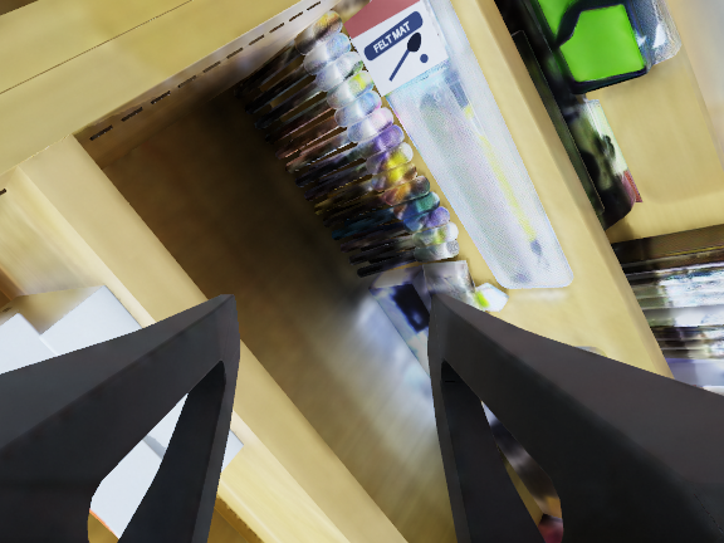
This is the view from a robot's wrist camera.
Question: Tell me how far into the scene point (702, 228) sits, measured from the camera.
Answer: 0.821 m

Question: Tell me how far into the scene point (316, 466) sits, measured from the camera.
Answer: 0.279 m

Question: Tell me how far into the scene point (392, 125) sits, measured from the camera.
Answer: 0.542 m

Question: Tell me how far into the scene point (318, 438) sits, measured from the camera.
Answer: 0.282 m

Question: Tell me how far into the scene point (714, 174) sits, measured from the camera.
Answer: 0.766 m

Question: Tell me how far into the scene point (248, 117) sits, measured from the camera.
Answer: 0.603 m

